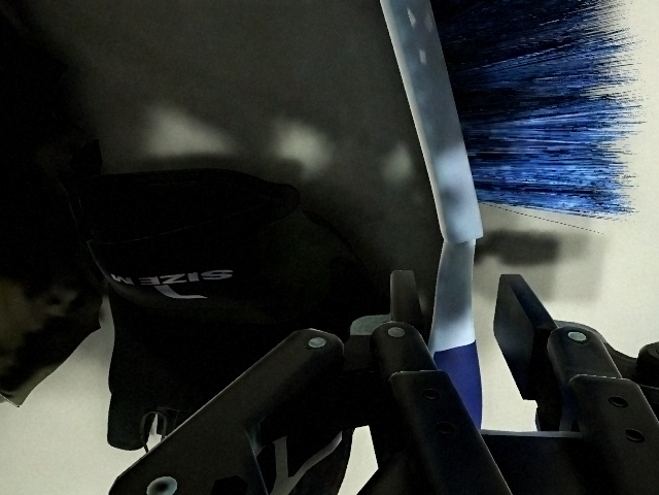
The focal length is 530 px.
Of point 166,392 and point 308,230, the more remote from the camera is point 166,392.
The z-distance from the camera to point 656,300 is 8 inches.
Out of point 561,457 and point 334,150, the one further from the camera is point 334,150.
